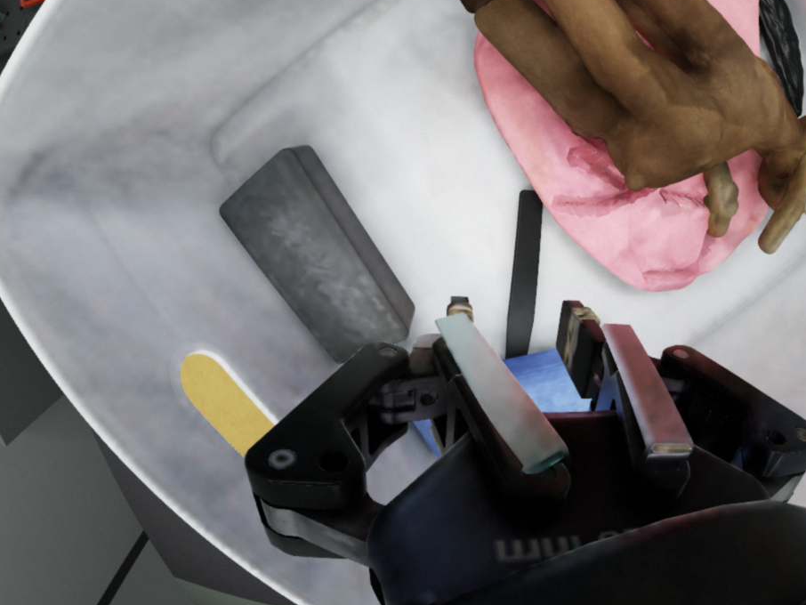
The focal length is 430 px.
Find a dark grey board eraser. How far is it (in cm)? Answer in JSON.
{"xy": [326, 248], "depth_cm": 20.3}
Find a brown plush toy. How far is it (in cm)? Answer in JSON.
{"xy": [698, 54], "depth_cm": 13.9}
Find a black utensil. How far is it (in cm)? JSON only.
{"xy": [527, 200], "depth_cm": 21.7}
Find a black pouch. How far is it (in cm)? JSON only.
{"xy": [786, 67], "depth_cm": 16.8}
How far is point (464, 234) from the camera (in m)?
0.230
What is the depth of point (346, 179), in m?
0.224
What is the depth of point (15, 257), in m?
0.091
